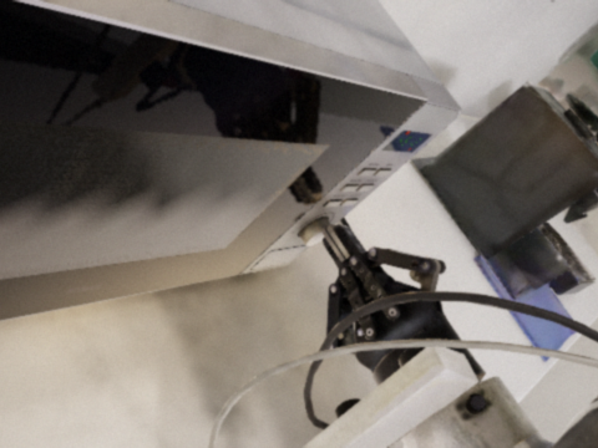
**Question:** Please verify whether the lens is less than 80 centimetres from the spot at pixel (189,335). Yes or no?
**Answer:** yes

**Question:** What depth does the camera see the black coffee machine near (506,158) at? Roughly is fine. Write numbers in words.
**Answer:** one hundred one centimetres

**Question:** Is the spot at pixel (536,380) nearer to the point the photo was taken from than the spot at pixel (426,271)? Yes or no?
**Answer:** no

